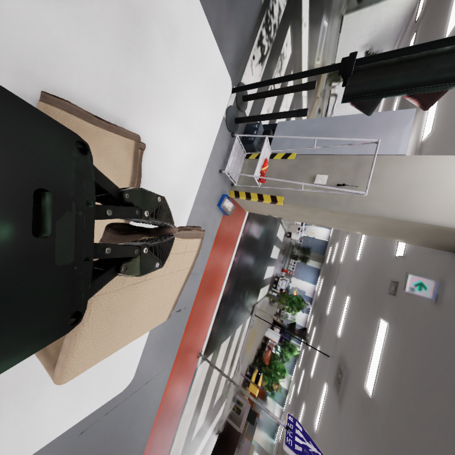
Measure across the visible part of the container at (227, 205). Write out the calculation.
Real size ≈ 28.7 cm
Edges: (220, 197), (231, 214)
Apparent size = √((231 - 220)² + (214 - 197)²) = 20 px
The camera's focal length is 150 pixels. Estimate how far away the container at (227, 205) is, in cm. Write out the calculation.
Depth = focal length × real size / apparent size = 150 × 28.7 / 20 = 215.2 cm
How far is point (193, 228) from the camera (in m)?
0.263
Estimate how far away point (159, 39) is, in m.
0.360
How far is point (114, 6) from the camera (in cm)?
28.5
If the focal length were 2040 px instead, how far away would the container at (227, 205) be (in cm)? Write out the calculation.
Depth = focal length × real size / apparent size = 2040 × 28.7 / 20 = 2927.4 cm
